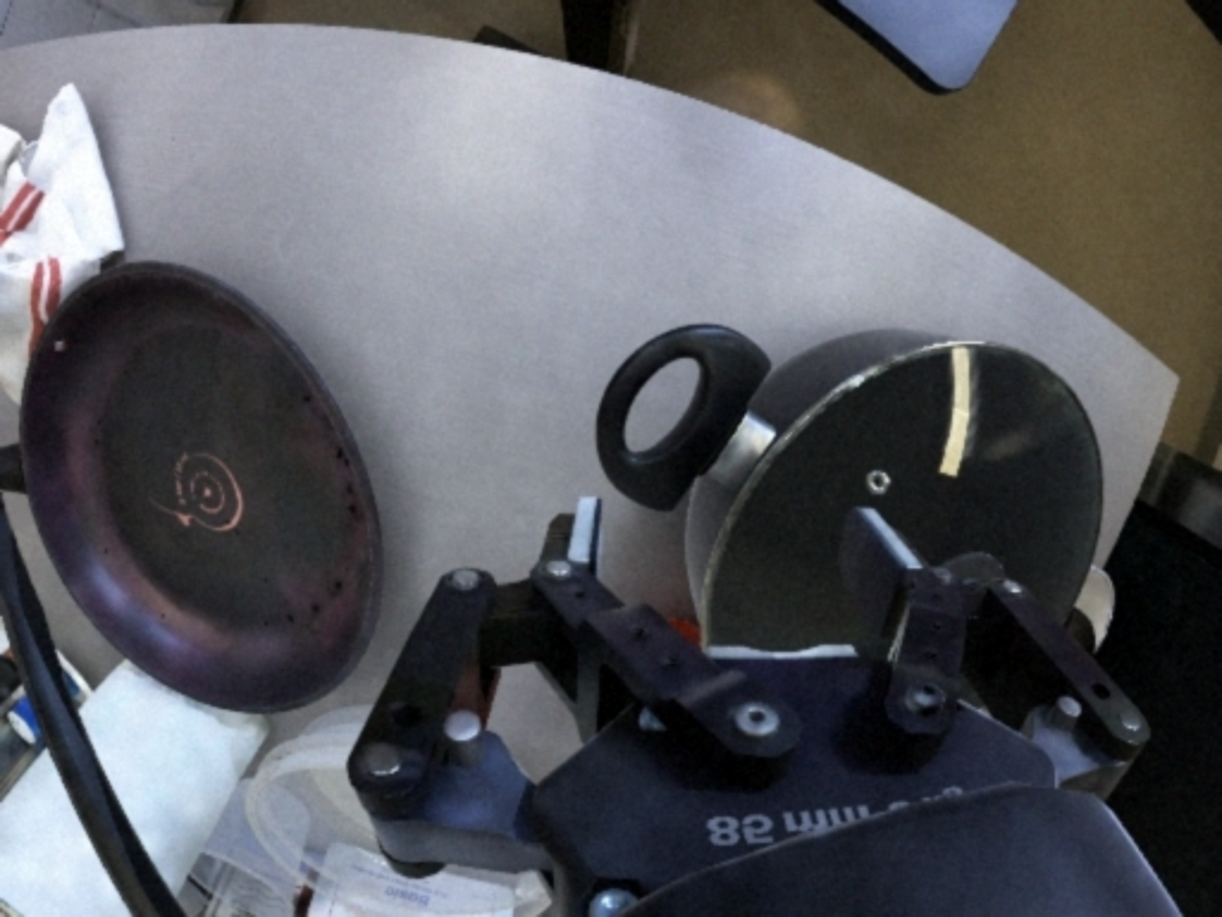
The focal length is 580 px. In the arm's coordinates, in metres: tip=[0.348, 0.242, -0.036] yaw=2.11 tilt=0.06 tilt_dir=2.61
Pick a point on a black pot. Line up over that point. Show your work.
Black pot: pixel (729, 368)
Going straight down, the gripper lands at: (689, 457)
Offset right in the picture: about 0.013 m
Offset up in the picture: about 0.035 m
Picture right, in the arm's axes = (cos(yaw), sin(yaw)) = (cos(2.11), sin(2.11)) = (-0.513, 0.858)
Picture up, in the arm's axes = (-sin(yaw), cos(yaw)) = (-0.858, -0.513)
Move = offset right * picture right + offset up * picture up = 0.013 * (-0.513, 0.858) + 0.035 * (-0.858, -0.513) = (-0.037, -0.007) m
Goal = tip + move = (0.348, 0.242) + (-0.037, -0.007) = (0.311, 0.235) m
Distance to move = sqrt((-0.037)^2 + (-0.007)^2) = 0.038 m
Lined up to begin with (within 0.02 m)? 0.038 >= 0.02, so no
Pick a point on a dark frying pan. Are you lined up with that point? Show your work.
Dark frying pan: pixel (247, 481)
Going straight down, the gripper lands at: (689, 457)
Offset right in the picture: about -0.265 m
Offset up in the picture: about -0.061 m
Picture right, in the arm's axes = (cos(yaw), sin(yaw)) = (cos(2.11), sin(2.11)) = (-0.513, 0.858)
Picture up, in the arm's axes = (-sin(yaw), cos(yaw)) = (-0.858, -0.513)
Move = offset right * picture right + offset up * picture up = -0.265 * (-0.513, 0.858) + (-0.061) * (-0.858, -0.513) = (0.188, -0.196) m
Goal = tip + move = (0.348, 0.242) + (0.188, -0.196) = (0.536, 0.046) m
Distance to move = sqrt(0.188^2 + (-0.196)^2) = 0.272 m
Lined up (within 0.02 m)? 0.272 >= 0.02, so no
